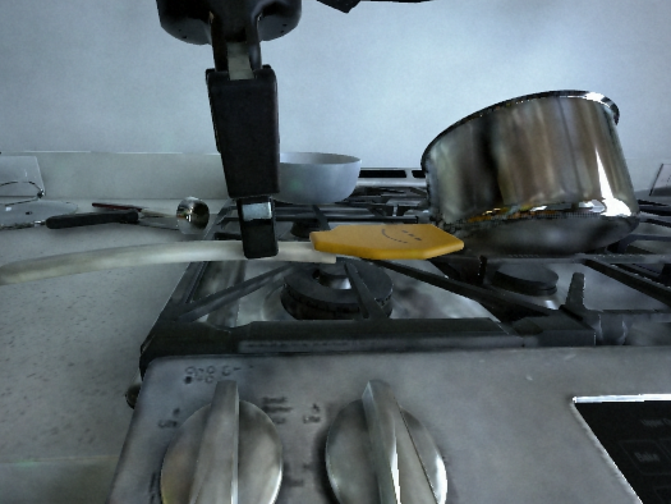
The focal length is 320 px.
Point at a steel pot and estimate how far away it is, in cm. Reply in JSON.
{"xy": [511, 151], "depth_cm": 25.0}
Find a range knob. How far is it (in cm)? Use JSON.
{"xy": [378, 435], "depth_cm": 12.8}
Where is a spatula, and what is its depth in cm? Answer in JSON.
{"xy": [210, 253], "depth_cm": 20.4}
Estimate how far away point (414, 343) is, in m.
0.193
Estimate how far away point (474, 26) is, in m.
0.668
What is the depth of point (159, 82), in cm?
67.4
